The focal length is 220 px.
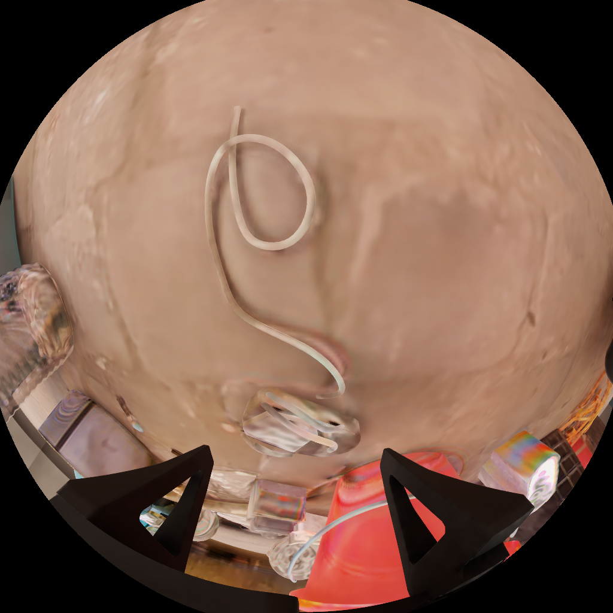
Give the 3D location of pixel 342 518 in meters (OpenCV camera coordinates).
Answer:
(0.025, 0.147, 0.103)

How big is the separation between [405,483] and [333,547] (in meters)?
0.105

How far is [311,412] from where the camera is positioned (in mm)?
110

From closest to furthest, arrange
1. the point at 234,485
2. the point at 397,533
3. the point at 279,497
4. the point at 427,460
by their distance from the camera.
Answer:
the point at 397,533, the point at 427,460, the point at 279,497, the point at 234,485

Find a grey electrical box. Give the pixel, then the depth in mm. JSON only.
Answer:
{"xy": [264, 514], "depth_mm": 135}

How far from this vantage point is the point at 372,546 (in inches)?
2.96

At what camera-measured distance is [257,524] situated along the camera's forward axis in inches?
5.10

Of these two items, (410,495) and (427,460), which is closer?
(410,495)

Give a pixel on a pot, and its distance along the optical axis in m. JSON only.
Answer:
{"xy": [109, 449], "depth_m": 0.133}

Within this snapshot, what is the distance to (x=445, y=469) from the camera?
122 millimetres

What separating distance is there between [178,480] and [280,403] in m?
0.062

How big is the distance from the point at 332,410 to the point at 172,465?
0.295 ft

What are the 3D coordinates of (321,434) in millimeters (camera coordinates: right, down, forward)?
(8, 73, 112)

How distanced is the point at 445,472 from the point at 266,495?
162 mm

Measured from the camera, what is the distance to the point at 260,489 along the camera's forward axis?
0.531 ft

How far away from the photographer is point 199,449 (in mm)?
83

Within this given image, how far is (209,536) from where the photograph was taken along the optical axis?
9.68 inches

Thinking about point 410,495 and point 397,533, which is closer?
point 397,533

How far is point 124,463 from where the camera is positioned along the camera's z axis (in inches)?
5.55
